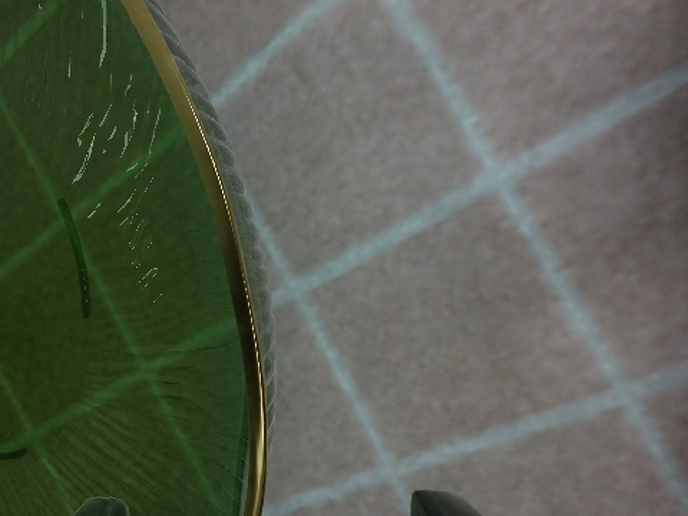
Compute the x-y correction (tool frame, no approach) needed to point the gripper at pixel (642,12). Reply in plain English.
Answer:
Shift it 5.4cm right and 6.9cm up.
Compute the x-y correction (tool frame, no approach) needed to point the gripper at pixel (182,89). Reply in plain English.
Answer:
Shift it 1.2cm left and 5.9cm up.
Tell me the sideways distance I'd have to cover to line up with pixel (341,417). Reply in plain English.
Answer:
1.6cm right, approximately.
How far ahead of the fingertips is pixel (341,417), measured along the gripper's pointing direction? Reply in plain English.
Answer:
About 5.5cm.
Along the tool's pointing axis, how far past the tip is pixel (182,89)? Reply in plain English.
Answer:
Estimated 2.5cm.
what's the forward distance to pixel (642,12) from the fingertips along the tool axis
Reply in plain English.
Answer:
About 2.9cm, forward only.
